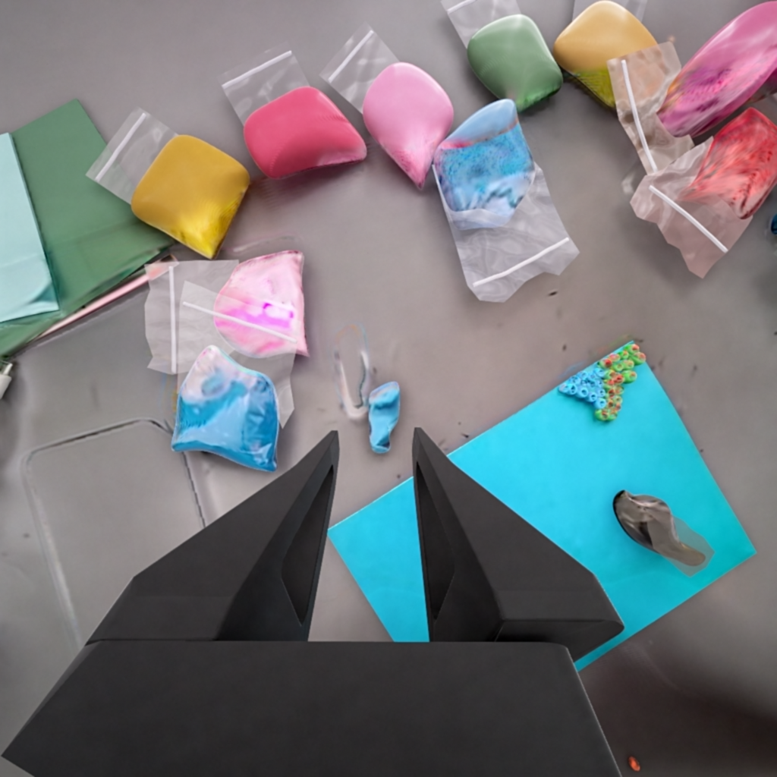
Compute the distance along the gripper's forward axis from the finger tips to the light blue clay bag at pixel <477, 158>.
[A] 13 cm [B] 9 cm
B
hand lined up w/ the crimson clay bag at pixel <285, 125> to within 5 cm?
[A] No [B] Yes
A
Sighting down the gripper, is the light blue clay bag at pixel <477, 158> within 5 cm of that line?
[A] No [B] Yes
A
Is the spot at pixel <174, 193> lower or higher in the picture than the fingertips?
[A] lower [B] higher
B
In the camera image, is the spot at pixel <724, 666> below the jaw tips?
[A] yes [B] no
A
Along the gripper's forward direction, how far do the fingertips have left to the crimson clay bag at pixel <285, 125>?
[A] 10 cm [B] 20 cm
A
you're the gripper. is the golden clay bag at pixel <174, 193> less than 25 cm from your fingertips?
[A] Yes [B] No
A
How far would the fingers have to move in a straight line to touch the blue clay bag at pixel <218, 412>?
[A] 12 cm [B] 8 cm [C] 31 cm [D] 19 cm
B
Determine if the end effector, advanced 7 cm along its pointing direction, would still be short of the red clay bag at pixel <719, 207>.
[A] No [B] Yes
B
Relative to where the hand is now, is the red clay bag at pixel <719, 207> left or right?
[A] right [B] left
A
